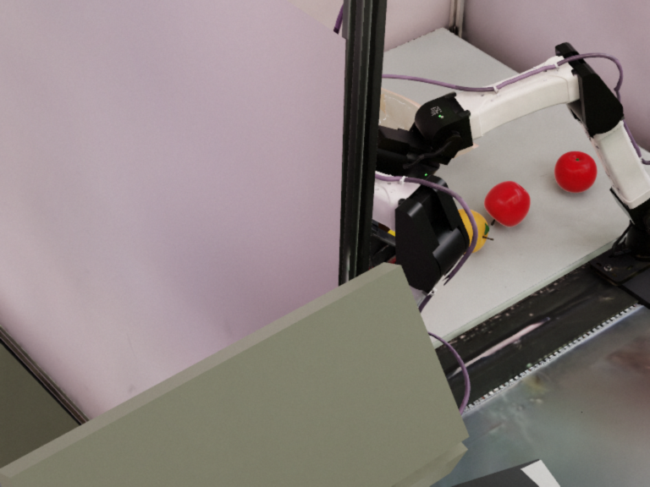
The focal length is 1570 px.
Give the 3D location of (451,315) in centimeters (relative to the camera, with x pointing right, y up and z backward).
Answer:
(20.6, -11.8, -256.6)

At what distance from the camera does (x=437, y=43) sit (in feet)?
10.550

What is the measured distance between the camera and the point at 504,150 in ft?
9.610

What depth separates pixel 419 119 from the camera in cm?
234.8

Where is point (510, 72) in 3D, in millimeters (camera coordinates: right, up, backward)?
(370, 342, -3136)

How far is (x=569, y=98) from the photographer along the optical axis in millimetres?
2361

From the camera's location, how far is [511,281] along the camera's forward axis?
263.5 cm

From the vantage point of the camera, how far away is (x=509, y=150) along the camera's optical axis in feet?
9.604

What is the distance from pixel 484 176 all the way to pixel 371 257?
1.618 feet

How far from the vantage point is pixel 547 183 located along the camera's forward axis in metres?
2.852

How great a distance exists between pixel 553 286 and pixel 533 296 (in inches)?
1.74

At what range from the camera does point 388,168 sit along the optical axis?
2.323m

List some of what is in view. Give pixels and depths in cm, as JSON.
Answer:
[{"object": "red fake apple", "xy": [575, 169], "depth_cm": 278.3}, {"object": "red fake fruit", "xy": [505, 206], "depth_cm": 269.9}]

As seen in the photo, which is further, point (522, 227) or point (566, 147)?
point (566, 147)

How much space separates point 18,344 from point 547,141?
41.65 inches

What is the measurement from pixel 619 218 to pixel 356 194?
1.285 metres

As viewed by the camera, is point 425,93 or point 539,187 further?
point 425,93

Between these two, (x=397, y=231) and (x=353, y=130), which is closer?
(x=353, y=130)
